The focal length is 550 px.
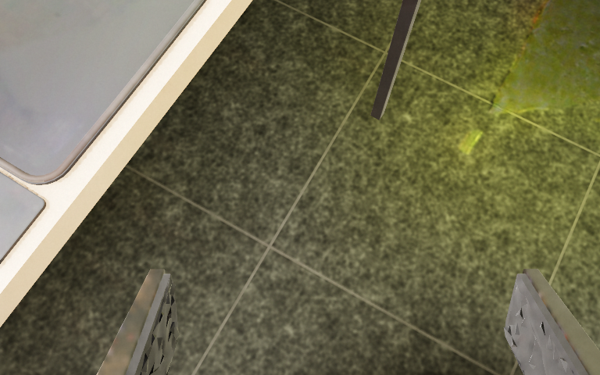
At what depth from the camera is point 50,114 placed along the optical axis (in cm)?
24.2

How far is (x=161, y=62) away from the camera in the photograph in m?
0.254

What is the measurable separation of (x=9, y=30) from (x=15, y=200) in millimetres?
85

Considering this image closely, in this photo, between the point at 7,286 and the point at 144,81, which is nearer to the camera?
the point at 7,286

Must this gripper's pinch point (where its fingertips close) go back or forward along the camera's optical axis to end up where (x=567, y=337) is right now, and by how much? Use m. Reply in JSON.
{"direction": "back", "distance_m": 0.029}

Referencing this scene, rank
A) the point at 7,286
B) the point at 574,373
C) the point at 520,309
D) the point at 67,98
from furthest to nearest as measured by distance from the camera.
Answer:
the point at 67,98 > the point at 7,286 > the point at 520,309 > the point at 574,373

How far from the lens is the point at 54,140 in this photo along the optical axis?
238 millimetres

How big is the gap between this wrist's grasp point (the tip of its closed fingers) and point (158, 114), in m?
0.146

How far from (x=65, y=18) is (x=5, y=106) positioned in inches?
1.98

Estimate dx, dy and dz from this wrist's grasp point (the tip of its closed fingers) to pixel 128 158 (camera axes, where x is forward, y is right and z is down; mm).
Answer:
(99, -92, -47)

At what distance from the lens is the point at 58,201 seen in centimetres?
23.2

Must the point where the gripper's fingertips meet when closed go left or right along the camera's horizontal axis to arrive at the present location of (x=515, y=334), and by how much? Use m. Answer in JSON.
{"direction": "right", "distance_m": 0.048}

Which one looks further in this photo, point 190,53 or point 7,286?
point 190,53

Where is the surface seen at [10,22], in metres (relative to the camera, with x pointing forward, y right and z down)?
(0.258, -0.136, -0.078)

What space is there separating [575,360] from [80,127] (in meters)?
0.207

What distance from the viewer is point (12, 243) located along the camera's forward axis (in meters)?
0.224

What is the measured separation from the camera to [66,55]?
0.252 metres

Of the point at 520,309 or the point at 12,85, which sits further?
the point at 12,85

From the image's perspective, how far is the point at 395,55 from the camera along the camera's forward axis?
0.836 meters

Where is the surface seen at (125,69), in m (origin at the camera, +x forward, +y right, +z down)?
(0.250, -0.079, -0.053)

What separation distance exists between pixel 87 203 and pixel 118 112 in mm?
43

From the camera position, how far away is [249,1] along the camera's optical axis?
0.933 feet

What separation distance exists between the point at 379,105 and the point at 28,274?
82.5 centimetres

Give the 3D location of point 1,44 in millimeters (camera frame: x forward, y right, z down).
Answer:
(254, -138, -66)

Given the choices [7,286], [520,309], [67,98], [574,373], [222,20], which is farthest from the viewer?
[222,20]

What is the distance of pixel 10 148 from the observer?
237 mm

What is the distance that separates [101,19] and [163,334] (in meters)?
0.175
